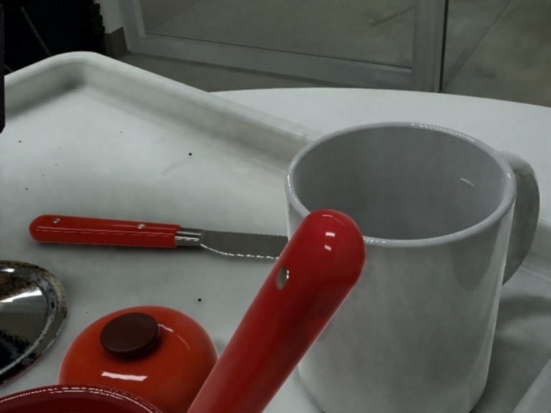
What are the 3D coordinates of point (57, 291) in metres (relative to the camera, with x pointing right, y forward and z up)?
(-0.110, 0.351, -0.043)

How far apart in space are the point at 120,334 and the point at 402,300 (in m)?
0.109

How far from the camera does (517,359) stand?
11.73 inches

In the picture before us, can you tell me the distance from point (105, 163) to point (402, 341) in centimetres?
28.1

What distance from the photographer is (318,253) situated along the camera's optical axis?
0.129 metres

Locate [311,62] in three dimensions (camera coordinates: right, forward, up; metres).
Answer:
(0.114, 2.228, 0.461)

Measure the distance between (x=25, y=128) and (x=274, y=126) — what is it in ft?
0.646

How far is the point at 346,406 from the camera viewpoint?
26.7 centimetres

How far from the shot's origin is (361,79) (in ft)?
7.136

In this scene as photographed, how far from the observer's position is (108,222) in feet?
1.262

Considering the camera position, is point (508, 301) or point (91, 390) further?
point (508, 301)

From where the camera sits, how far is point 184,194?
42.2 cm

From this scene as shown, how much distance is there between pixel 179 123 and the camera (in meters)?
0.491

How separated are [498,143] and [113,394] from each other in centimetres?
33.8

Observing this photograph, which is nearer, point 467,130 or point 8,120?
point 467,130

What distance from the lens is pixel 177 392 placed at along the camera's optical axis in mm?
256
